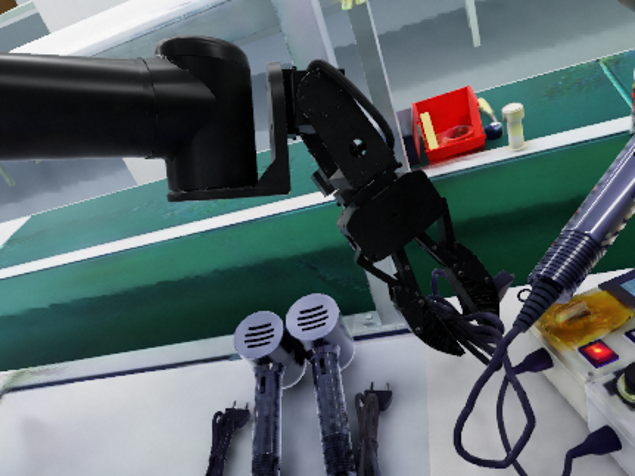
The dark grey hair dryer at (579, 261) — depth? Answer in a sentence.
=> The depth is 0.407 meters.
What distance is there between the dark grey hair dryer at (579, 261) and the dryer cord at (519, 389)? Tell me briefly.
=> Estimated: 0.106 meters.
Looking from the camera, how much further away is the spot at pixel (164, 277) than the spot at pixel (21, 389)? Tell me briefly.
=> 0.182 meters, approximately.
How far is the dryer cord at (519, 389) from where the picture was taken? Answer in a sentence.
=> The dryer cord at (519, 389) sits about 0.430 meters away.
